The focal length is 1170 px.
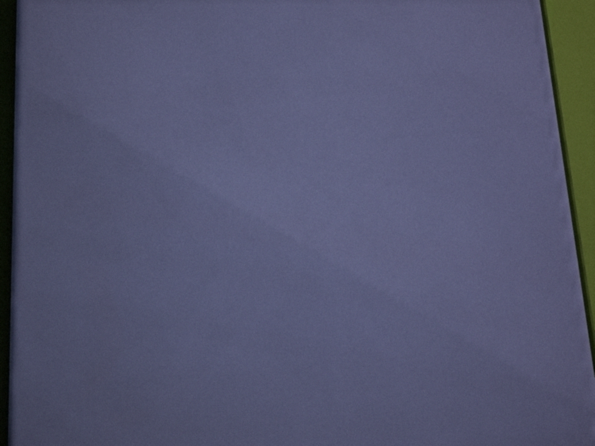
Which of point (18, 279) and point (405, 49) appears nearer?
point (18, 279)

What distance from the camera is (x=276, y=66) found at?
20.56 inches

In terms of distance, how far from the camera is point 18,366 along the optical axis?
474mm

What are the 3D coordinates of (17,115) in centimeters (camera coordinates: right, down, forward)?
(-12.2, -4.7, 51.1)

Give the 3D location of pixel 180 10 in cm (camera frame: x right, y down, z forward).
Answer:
(-5.3, -9.7, 53.0)

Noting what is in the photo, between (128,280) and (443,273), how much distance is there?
0.132 metres

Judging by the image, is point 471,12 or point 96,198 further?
point 471,12

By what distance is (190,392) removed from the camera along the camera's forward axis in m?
0.473

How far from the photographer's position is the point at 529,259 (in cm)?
49.6

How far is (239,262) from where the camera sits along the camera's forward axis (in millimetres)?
492

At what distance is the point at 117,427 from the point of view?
0.467 metres

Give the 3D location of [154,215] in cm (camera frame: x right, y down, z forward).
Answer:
(-6.1, -0.3, 49.7)

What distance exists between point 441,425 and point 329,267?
8.0 cm

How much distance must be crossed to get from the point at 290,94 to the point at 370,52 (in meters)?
0.042

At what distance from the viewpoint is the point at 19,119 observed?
51.0 cm

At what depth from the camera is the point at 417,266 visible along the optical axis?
1.618ft

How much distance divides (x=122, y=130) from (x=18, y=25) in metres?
0.071

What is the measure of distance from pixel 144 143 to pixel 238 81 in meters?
0.051

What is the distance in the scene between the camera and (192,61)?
52.2cm

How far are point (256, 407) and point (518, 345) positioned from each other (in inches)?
4.37
